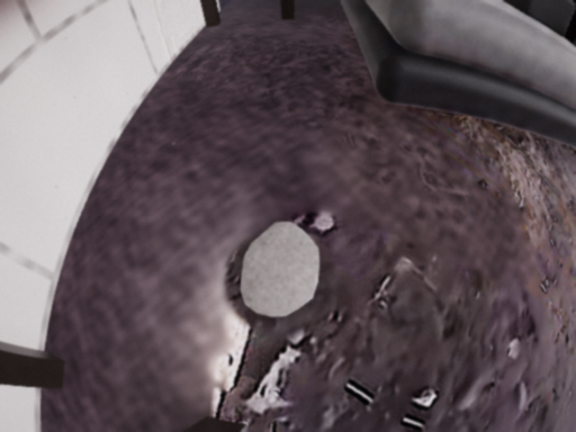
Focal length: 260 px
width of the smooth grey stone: 65 mm.
